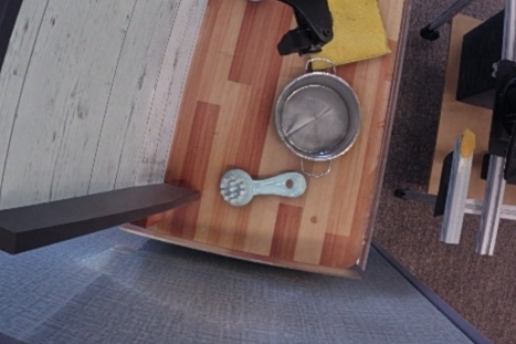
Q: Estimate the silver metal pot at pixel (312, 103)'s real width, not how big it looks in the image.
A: 98 mm.
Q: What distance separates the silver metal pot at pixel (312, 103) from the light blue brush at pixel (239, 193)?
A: 133 mm.
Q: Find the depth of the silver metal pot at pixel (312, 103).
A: 499 mm.
